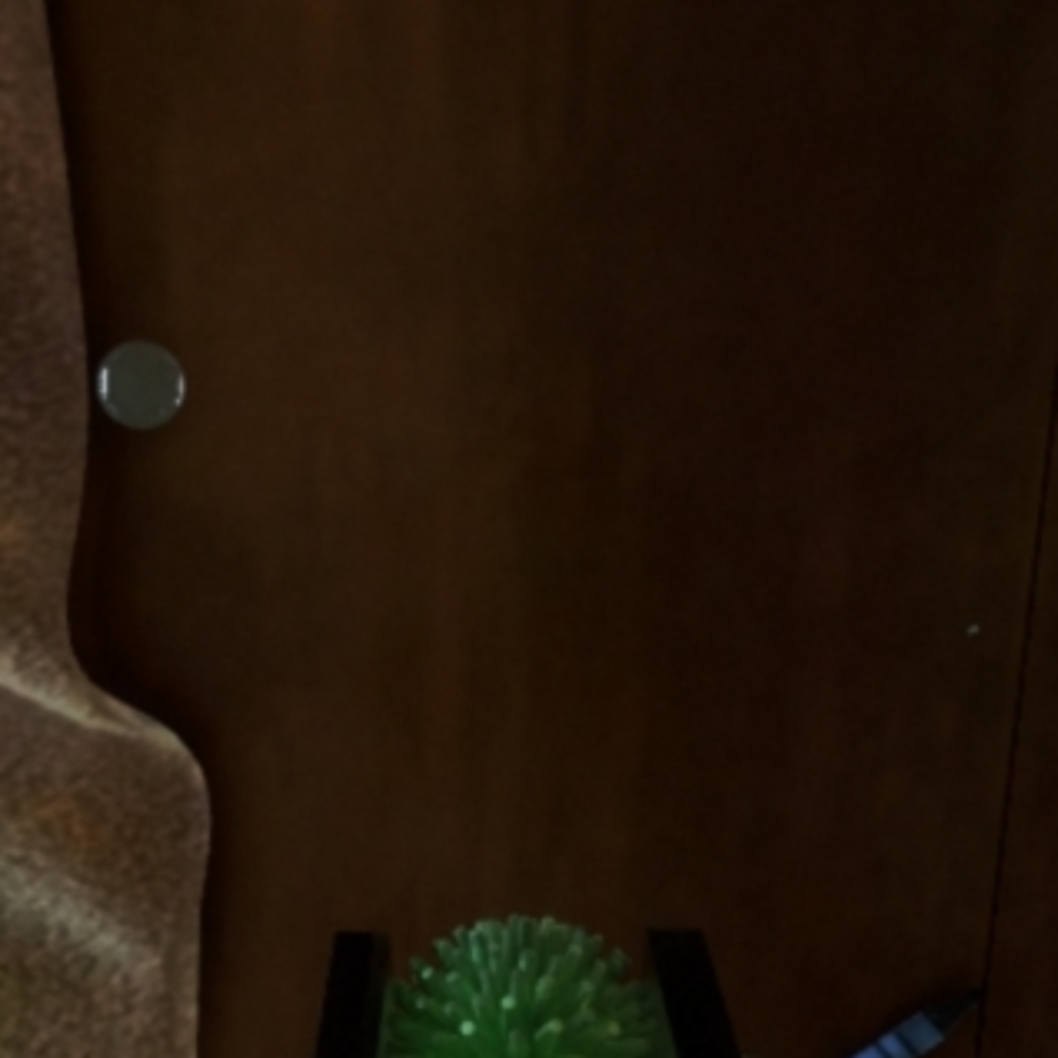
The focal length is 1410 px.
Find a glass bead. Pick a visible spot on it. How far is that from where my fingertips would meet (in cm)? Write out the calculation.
Where the fingertips would meet: at (517, 991), depth ≈ 18.4 cm
Glass bead: at (131, 380), depth ≈ 29.5 cm
Forward = object depth − fingertip depth = 29.5 − 18.4 = 11.1 cm
Right of the fingertips ≈ -7.7 cm
Down from the fingertips ≈ -10.2 cm
Total distance = √(forward² + right² + down²) = √(11.1² + (-7.7)² + (-10.2)²) = 16.9 cm
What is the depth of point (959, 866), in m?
0.330
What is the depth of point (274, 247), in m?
0.296
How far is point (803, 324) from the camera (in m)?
0.297
